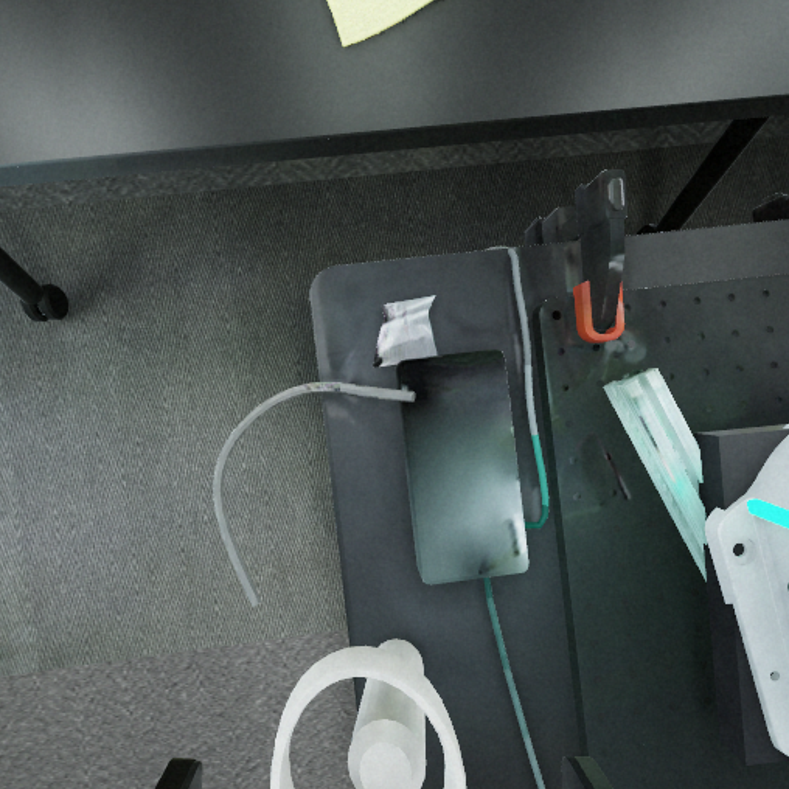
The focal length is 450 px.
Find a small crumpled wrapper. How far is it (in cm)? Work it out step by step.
Pixel: (409, 320)
Endpoints: (380, 332), (431, 330)
Size in the image = sqrt((431 - 380)**2 + (332 - 330)**2) = 51 px
Real size ~ 3.6 cm
Depth = focal length * real size / size in the image = 450 * 3.6 / 51 = 31.8 cm
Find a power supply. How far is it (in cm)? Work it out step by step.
Pixel: (435, 440)
Endpoints: (448, 354), (474, 579)
Size in the image = sqrt((474 - 448)**2 + (579 - 354)**2) = 226 px
Real size ~ 14.8 cm
Depth = focal length * real size / size in the image = 450 * 14.8 / 226 = 29.5 cm
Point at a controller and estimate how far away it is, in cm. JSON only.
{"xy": [385, 743], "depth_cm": 20.2}
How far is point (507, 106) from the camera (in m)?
0.347
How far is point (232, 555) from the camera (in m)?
0.307
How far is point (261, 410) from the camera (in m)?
0.309
